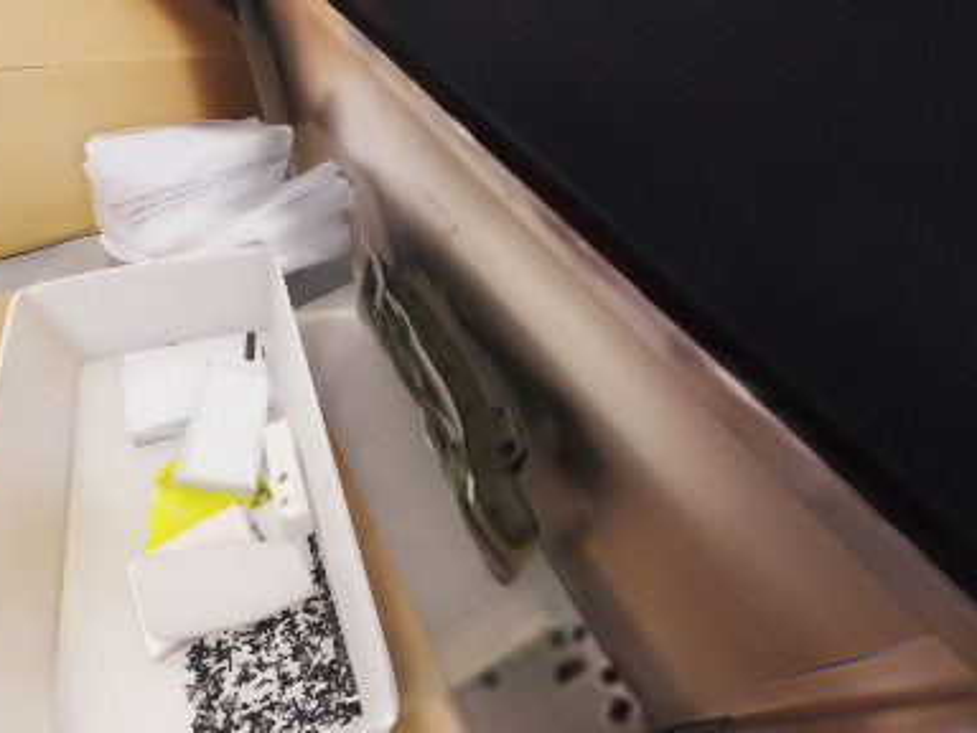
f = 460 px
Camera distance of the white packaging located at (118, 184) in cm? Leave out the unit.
46.3

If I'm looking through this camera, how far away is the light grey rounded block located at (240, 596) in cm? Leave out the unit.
28.2

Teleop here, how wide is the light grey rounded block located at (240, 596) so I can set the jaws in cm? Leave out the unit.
5.3

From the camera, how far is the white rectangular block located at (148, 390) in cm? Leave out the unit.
37.5

